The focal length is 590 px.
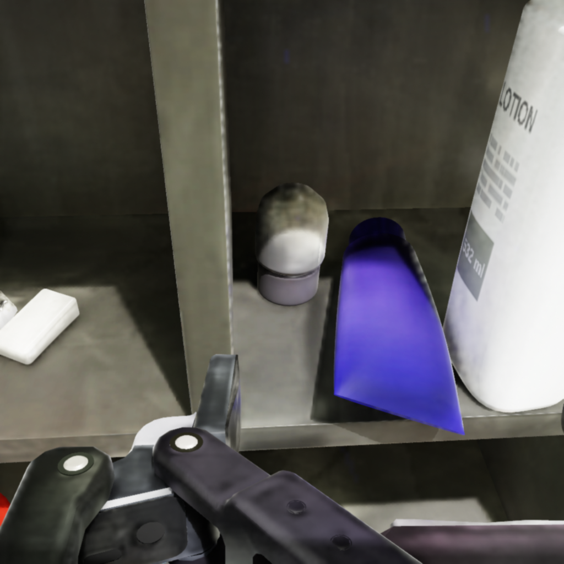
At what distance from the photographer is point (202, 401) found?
12.6 cm

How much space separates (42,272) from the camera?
0.384 meters

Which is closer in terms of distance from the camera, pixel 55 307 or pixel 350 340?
pixel 350 340

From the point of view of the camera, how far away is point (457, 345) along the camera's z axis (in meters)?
0.312

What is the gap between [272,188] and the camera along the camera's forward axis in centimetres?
43.5

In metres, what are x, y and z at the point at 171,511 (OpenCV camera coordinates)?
(-0.019, 0.040, 0.104)

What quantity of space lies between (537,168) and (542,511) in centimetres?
33.7

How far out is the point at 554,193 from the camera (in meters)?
0.224

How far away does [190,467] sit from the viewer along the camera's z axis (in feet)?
0.328

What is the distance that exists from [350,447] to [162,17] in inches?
18.94

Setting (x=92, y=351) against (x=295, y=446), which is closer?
(x=295, y=446)

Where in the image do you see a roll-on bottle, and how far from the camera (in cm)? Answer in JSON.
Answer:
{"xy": [293, 277], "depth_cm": 34.8}

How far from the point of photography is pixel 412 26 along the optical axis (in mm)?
370

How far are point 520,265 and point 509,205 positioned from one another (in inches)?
1.01

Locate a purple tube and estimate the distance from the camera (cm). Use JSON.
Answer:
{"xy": [397, 322], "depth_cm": 30.1}

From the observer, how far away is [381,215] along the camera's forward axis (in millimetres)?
446

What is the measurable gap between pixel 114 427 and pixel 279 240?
0.130 meters

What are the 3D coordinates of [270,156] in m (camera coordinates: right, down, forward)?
(-0.008, -0.089, 0.418)

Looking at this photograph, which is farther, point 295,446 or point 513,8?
point 513,8
